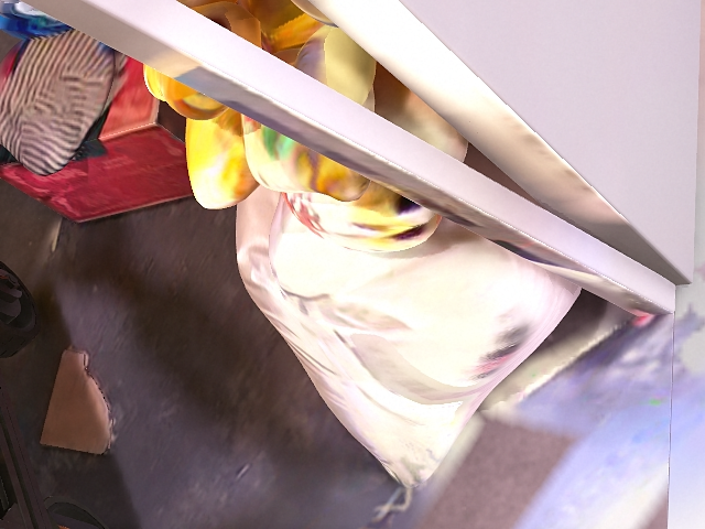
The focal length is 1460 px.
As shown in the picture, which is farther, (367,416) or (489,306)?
(367,416)

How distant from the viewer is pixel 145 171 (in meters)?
1.769

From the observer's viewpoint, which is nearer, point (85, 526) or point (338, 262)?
point (338, 262)

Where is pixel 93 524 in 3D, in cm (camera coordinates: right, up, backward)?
(-29.5, -29.5, -166.1)

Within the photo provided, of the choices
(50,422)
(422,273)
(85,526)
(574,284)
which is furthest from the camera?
(50,422)

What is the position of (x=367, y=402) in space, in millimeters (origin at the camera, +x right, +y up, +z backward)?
(15, -136, -1436)

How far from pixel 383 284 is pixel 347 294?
0.037 m

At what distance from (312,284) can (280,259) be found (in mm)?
40

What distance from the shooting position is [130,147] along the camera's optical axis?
1712mm

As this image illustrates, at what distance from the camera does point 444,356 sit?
1344mm

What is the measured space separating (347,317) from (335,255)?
61 mm

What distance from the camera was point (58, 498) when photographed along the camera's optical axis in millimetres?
1630

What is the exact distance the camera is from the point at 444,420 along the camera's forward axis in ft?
4.833

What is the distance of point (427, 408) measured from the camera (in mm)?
1437

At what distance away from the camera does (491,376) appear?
4.604 ft

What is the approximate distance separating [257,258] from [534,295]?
11.65 inches

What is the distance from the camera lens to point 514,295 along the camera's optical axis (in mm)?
1299

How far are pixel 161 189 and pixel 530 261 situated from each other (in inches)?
25.28

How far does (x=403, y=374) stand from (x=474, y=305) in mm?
123

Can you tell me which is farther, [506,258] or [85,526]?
[85,526]

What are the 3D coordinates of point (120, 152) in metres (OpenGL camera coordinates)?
(-0.274, 0.132, -1.727)

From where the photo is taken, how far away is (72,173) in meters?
1.786

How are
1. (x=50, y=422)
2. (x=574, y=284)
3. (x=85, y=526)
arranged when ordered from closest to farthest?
(x=574, y=284), (x=85, y=526), (x=50, y=422)
